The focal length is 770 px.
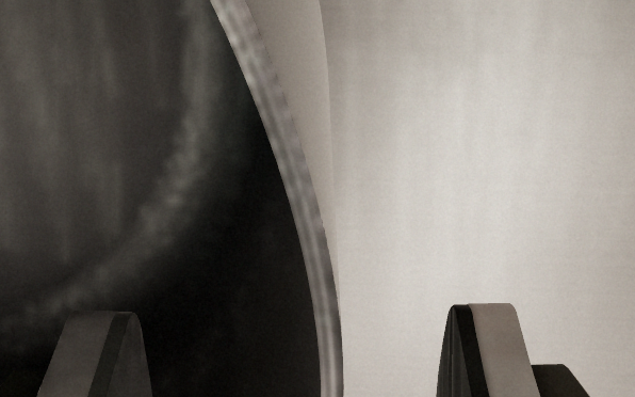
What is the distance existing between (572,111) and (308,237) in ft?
0.422

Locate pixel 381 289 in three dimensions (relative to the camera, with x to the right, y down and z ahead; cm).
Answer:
(1.8, 2.5, 21.0)

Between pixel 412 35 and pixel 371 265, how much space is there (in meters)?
0.065

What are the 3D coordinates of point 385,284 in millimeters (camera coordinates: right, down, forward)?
(18, 23, 209)

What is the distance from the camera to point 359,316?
21.6 centimetres

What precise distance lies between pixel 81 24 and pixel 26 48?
0.048 feet

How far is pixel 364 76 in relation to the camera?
0.572 ft

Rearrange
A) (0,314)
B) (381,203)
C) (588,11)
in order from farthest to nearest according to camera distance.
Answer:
(0,314)
(381,203)
(588,11)

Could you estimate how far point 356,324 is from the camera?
0.218 m

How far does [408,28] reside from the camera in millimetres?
168

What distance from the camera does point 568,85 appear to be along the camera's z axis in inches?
6.88

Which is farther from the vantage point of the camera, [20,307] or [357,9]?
[20,307]

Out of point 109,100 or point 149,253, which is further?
point 149,253

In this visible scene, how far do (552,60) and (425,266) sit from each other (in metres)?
0.064

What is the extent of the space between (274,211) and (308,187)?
106 mm

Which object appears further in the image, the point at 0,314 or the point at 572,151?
the point at 0,314

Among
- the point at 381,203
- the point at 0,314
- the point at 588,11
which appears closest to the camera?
the point at 588,11

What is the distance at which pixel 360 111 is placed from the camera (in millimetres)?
179

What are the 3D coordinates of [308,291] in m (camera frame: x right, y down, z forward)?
(-0.001, 0.015, 0.125)

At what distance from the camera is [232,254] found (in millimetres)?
185

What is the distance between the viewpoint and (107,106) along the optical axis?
177 mm

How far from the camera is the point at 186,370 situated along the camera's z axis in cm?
18.9

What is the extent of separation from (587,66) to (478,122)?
27 millimetres
